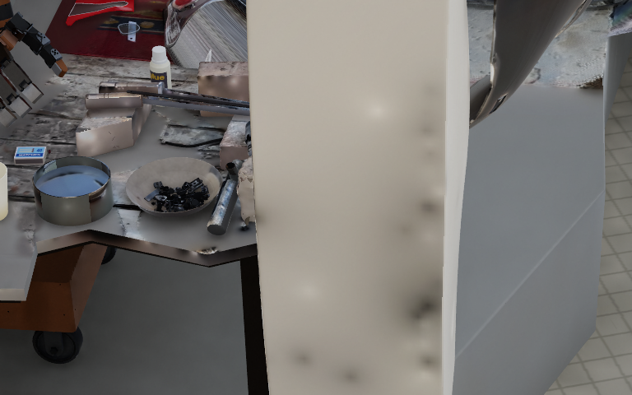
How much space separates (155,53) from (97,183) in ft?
1.36

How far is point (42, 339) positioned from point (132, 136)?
0.87 m

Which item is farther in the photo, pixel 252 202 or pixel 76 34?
pixel 76 34

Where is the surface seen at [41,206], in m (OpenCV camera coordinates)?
(-0.573, 0.020, 3.832)

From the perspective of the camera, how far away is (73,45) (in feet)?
14.66

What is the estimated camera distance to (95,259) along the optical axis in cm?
478.5

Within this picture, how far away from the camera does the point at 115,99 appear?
405.7 centimetres

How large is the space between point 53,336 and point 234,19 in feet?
3.23

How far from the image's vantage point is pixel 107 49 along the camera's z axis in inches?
175.06

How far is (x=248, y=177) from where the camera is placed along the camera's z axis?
3.75 m

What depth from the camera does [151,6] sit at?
182.07 inches

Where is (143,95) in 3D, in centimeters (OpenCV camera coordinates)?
(-38.1, -22.6, 405.5)

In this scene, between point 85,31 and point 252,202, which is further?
point 85,31

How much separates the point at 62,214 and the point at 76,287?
0.81 meters

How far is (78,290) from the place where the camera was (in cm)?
462.5

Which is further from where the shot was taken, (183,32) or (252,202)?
(183,32)

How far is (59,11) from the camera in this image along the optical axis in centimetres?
461.6

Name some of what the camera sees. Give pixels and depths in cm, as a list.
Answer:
- brick (113, 132): 403.8 cm
- gas burner torch (225, 197): 379.4 cm
- shallow beige bowl (172, 166): 395.3 cm
- matchbox (27, 155): 402.8 cm
- wooden tool handle (90, 99): 405.8 cm
